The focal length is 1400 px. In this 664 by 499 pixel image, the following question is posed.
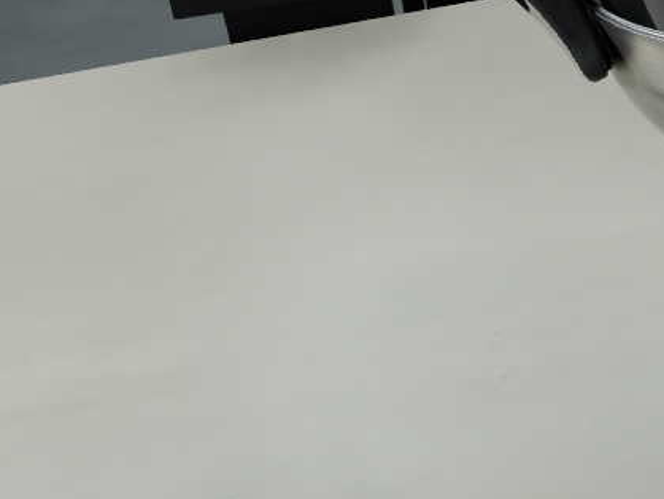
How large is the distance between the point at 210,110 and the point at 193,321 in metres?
0.150

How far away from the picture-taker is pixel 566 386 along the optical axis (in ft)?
1.364

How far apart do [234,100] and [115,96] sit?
61 mm

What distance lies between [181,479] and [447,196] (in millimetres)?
157

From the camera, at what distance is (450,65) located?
59.4cm

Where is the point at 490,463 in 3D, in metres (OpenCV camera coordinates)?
(0.044, 0.059, 0.396)

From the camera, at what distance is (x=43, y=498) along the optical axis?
0.415m

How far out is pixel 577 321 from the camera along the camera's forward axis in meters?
0.439

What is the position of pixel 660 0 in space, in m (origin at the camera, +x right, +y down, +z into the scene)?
(0.081, -0.061, 0.341)

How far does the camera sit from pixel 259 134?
57.3cm

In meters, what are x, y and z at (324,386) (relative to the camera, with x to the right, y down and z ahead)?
(-0.002, 0.042, 0.435)

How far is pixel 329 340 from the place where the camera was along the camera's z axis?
45.3 cm

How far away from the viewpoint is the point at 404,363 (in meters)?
0.437

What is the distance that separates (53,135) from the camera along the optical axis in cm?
60.4

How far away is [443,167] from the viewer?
0.528 meters
